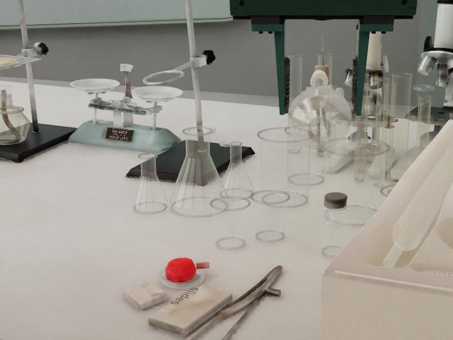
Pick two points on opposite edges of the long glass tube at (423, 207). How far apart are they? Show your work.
True span ~ 2.4 cm
Edges: (411, 199), (435, 215)
Span in pixels = sqrt((435 - 411)**2 + (215 - 199)**2) = 29 px
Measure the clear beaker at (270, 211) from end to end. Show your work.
True span ~ 6.7 cm
Edges: (270, 190), (270, 242)
Span in pixels = 242 - 190 = 52 px
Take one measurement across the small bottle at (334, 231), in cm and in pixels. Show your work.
True span ~ 3.3 cm
Edges: (321, 231), (350, 231)
Span in pixels = 350 - 321 = 29 px
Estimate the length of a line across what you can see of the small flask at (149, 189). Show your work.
True span ~ 8.3 cm
Edges: (149, 153), (149, 214)
Span in pixels = 214 - 153 = 61 px
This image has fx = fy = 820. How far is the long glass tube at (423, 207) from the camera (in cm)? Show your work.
Distance from the camera = focal length * true span / span in pixels = 820 * 2.4 / 29 = 67.9 cm
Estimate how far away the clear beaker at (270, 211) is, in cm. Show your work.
Distance from the camera = focal length * true span / span in pixels = 820 * 6.7 / 52 = 105.7 cm
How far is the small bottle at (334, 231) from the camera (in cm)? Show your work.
Distance from the camera = focal length * true span / span in pixels = 820 * 3.3 / 29 = 93.3 cm
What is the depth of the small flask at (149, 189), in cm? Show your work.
Distance from the camera = focal length * true span / span in pixels = 820 * 8.3 / 61 = 111.6 cm
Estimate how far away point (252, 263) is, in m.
0.93
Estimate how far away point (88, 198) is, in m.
1.16
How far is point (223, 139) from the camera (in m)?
1.45
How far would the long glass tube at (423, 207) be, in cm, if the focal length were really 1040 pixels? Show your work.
Distance from the camera = focal length * true span / span in pixels = 1040 * 2.4 / 29 = 86.1 cm
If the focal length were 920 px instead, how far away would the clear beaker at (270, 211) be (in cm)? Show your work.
Distance from the camera = focal length * true span / span in pixels = 920 * 6.7 / 52 = 118.5 cm
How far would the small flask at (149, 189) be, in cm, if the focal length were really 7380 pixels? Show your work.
Distance from the camera = focal length * true span / span in pixels = 7380 * 8.3 / 61 = 1004.2 cm
